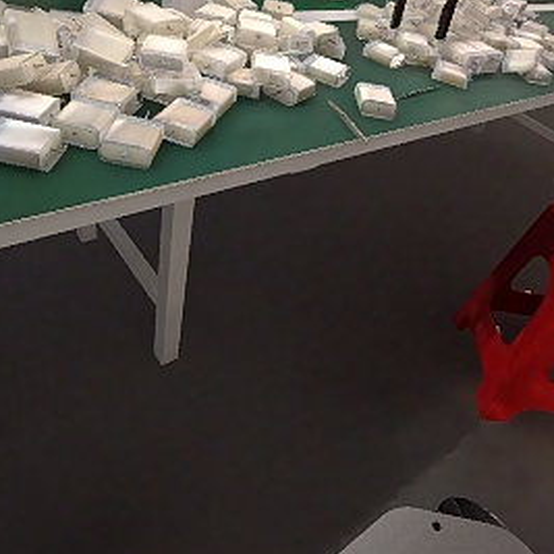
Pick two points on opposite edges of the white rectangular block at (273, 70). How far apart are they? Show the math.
Actual size ≈ 4.2 cm
Endpoints: (251, 66), (290, 73)
Apparent size = √((290 - 251)² + (73 - 66)²) = 40 px
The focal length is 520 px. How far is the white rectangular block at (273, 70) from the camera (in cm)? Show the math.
Depth = focal length × actual size / apparent size = 520 × 4.2 / 40 = 54.6 cm
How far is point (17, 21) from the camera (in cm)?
46.8
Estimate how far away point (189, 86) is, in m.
0.498
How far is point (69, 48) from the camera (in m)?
0.494
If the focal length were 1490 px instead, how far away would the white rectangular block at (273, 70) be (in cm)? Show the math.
Depth = focal length × actual size / apparent size = 1490 × 4.2 / 40 = 156.4 cm
